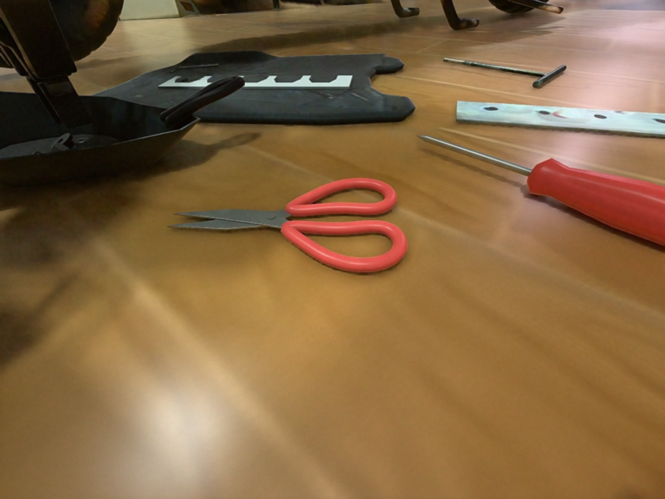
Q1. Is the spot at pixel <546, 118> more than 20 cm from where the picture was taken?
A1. yep

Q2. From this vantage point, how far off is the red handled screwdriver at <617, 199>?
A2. around 17.0 cm

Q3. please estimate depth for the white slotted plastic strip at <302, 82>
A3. around 38.5 cm

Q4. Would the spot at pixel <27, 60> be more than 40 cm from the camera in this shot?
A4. nope

